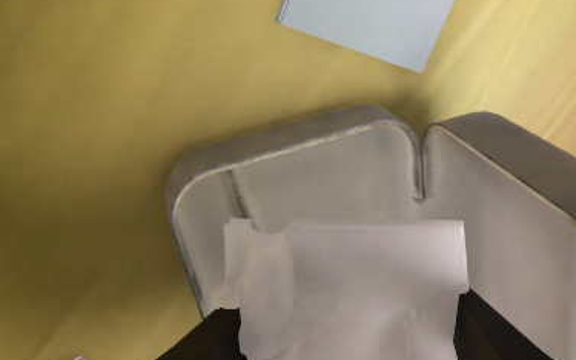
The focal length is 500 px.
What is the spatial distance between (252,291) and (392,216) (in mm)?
70

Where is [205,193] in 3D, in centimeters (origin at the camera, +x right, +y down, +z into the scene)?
(-2.1, 0.3, 13.0)

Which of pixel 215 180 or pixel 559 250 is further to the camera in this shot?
pixel 215 180

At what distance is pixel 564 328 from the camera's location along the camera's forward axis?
113 millimetres

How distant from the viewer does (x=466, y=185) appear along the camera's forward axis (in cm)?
12.9

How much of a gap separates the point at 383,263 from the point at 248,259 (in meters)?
0.03

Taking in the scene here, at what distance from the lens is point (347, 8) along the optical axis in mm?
117

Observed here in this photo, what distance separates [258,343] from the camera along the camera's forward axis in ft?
0.30

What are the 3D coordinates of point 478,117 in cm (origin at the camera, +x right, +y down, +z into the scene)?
(4.3, -1.4, 10.9)

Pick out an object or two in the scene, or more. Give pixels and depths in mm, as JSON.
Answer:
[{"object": "white cloth", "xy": [370, 323], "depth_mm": 107}]

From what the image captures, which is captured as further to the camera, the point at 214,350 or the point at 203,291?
the point at 203,291

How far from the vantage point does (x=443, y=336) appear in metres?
0.10

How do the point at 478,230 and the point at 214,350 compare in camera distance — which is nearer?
the point at 214,350

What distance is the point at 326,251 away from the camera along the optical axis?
0.323ft

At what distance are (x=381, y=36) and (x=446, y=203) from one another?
4.8 cm

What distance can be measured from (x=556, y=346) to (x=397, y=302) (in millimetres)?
49

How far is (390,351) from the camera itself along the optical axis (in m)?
0.11

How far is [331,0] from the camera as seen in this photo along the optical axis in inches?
4.54
